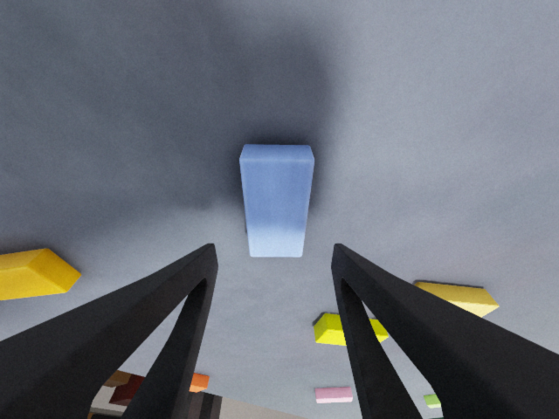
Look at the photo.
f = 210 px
Jaw opening for the blue block at (268, 197)?
3.0 centimeters

Please determine how far apart the golden yellow block at (45, 267) and the pink block at (337, 395) are.
43.0 centimeters

